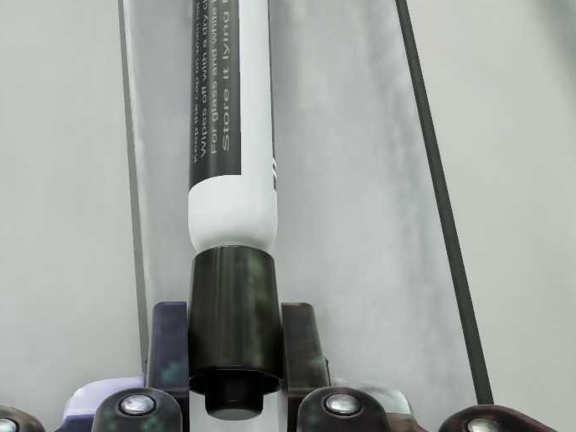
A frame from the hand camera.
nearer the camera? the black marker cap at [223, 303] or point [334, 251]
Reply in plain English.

Of the black marker cap at [223, 303] and point [334, 251], the shallower in depth is the black marker cap at [223, 303].

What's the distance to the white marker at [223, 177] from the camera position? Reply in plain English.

The scene depth at the white marker at [223, 177] is 16.0cm.

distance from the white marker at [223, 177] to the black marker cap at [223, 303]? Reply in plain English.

The distance separating the white marker at [223, 177] and the black marker cap at [223, 303] is roughly 2.5cm.

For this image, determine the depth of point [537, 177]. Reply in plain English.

In camera coordinates, point [537, 177] has a depth of 61.4cm.

